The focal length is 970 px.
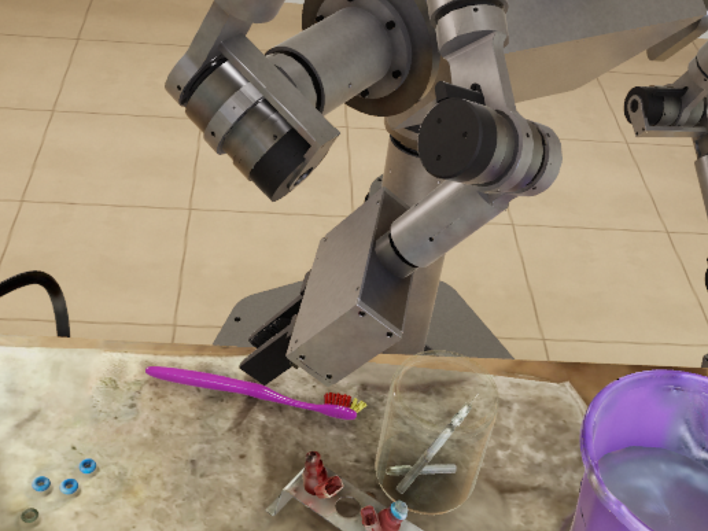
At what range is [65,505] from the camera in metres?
0.77

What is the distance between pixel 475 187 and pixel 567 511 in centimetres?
32.8

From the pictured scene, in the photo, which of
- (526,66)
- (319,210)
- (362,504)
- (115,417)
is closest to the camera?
(362,504)

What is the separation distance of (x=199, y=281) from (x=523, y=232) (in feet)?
2.90

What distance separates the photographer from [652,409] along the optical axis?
0.78m

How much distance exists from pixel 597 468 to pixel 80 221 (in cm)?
199.4

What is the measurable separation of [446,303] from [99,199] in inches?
42.70

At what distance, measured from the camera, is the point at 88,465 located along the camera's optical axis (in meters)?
0.80

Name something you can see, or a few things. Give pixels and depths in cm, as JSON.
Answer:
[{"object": "dark red fitting", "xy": [316, 482], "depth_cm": 74.0}, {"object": "clear container", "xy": [420, 412], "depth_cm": 83.6}]

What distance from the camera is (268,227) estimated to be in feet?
8.28

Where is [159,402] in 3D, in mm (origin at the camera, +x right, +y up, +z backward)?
(-172, -121, -855)

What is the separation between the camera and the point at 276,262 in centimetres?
242.1

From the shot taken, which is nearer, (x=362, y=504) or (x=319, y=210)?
(x=362, y=504)

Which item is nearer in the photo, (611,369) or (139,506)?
(139,506)

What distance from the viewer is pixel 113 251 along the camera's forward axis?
2385mm

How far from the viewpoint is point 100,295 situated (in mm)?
2265

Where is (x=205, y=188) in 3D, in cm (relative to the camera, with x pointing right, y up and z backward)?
(-40.3, 20.8, -261.6)

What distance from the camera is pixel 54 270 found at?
7.581 ft
